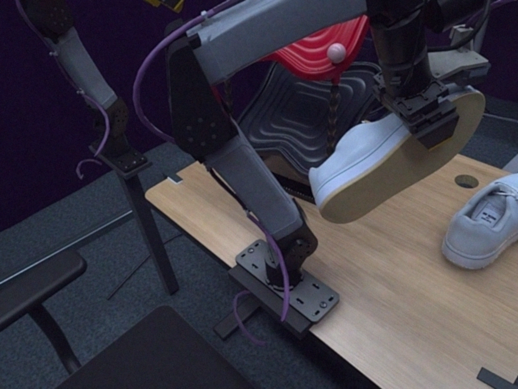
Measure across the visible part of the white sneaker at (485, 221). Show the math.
Actual size: about 11.3 cm
Edges: (468, 201), (508, 246)
Size in the image = sqrt((508 - 468)^2 + (246 - 201)^2) = 60 px
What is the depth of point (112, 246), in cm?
167.8
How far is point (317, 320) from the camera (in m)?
0.637
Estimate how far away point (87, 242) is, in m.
1.697
